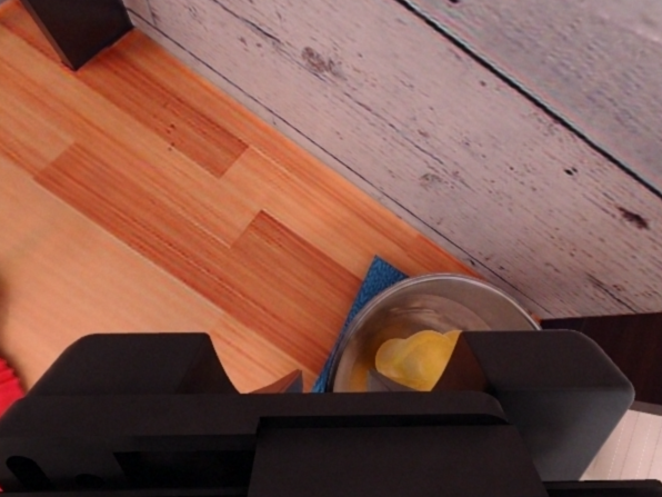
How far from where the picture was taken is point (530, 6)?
0.094m

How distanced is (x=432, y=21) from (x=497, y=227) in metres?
0.105

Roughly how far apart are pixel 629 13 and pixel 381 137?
0.338ft

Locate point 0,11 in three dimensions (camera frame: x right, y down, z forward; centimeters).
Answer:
(-19.6, -14.1, 21.4)

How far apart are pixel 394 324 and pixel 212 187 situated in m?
0.135

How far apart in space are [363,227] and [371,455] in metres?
0.191

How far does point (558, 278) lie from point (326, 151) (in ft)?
0.491

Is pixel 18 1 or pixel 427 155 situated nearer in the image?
pixel 427 155

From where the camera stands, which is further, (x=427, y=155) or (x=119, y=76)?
(x=119, y=76)

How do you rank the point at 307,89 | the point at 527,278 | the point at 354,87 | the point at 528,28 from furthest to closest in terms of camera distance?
1. the point at 527,278
2. the point at 307,89
3. the point at 354,87
4. the point at 528,28

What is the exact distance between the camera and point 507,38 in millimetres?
104

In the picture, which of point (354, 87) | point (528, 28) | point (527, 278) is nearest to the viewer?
point (528, 28)

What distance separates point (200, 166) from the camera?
0.213 metres

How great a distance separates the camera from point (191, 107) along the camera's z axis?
22.2 cm

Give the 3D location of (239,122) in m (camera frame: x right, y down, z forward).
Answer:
(-0.058, -0.080, 0.225)

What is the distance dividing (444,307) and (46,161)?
23.8 centimetres

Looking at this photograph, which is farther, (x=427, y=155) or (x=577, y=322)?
(x=577, y=322)

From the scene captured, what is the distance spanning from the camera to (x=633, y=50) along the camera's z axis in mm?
89

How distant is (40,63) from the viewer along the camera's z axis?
21.1 centimetres

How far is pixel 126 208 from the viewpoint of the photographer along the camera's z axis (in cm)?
20.0

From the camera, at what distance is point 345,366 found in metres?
0.192

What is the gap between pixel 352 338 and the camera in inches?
7.59

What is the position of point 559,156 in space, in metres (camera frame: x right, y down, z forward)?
(0.083, -0.034, 0.125)
